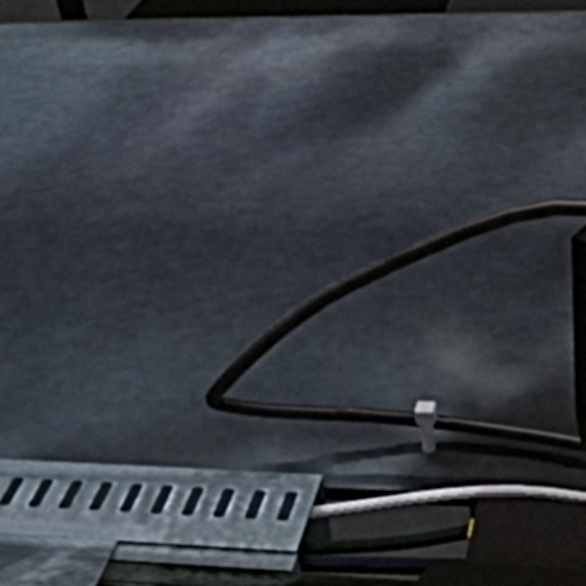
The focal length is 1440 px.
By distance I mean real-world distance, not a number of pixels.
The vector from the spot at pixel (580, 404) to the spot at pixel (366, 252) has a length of 0.297 m.
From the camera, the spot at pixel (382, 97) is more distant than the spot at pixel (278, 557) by 0.244 m.
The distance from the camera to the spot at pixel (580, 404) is 0.262 m.
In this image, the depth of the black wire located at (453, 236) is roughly 0.405 m.
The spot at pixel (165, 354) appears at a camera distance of 0.518 m.
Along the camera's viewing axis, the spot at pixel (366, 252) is 0.556 m out.
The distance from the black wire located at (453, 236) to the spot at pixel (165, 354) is 0.150 m.
